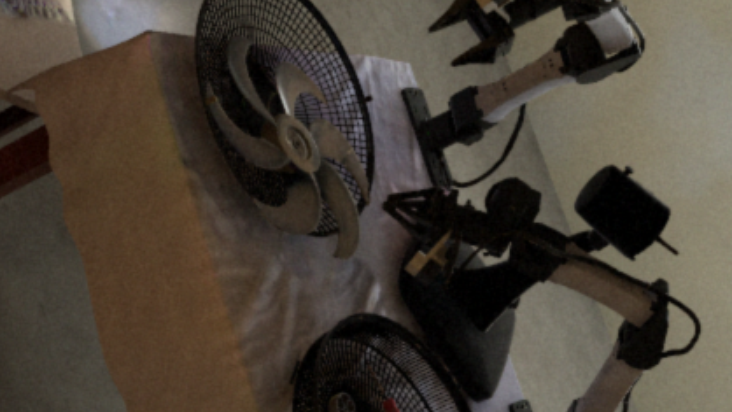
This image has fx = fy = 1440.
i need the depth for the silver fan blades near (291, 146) Roughly 2.20 m from the viewpoint.
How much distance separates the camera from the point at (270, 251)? Around 2.17 m.
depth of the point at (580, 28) The depth is 2.47 m.
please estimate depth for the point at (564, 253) That's 2.25 m.
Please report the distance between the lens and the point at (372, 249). Looks like 2.41 m.
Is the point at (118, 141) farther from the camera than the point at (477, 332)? Nope
